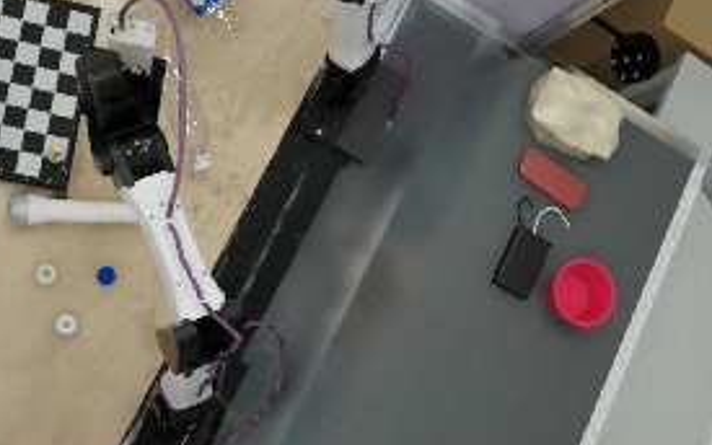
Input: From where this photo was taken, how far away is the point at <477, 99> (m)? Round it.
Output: around 2.0m
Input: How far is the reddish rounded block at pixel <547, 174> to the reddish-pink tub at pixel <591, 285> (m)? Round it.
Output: around 0.2m
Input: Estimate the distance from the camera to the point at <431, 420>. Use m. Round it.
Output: around 1.8m
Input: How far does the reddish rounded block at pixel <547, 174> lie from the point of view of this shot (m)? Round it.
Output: around 2.0m
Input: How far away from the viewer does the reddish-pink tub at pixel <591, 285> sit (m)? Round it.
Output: around 2.0m
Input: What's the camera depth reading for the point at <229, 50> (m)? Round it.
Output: around 1.8m
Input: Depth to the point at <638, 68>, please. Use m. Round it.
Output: around 1.9m
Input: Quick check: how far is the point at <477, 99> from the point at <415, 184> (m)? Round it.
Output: around 0.2m
